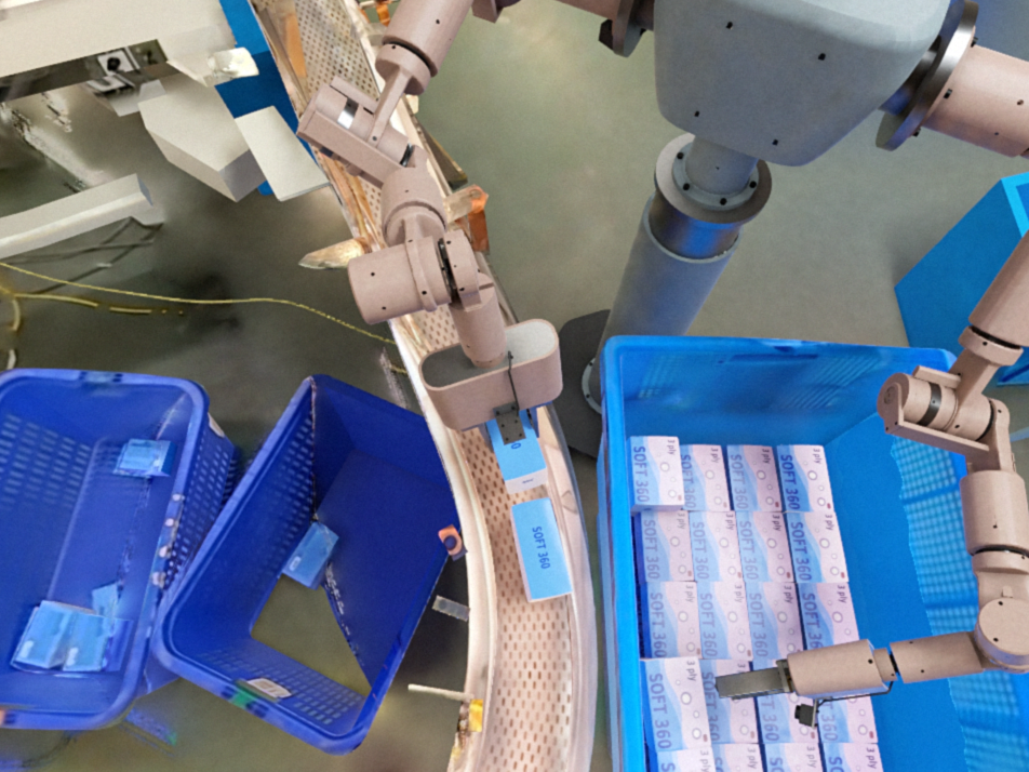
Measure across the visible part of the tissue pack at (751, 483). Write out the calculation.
Actual size ≈ 12.2 cm
Edge pixels: (746, 445), (756, 511)
Apparent size = √((756 - 746)² + (511 - 445)²) = 67 px
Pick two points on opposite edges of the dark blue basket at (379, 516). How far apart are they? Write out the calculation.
Actual size ≈ 48.2 cm
Edge pixels: (224, 505), (423, 611)
Apparent size = √((423 - 224)² + (611 - 505)²) = 225 px
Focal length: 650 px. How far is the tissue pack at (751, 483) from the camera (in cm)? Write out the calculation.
Depth = focal length · actual size / apparent size = 650 · 12.2 / 67 = 118.4 cm
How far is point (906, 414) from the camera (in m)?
0.83
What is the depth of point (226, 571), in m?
1.44
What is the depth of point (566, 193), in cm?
215.1
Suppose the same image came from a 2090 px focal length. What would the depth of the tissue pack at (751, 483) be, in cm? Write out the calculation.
Depth = focal length · actual size / apparent size = 2090 · 12.2 / 67 = 380.6 cm
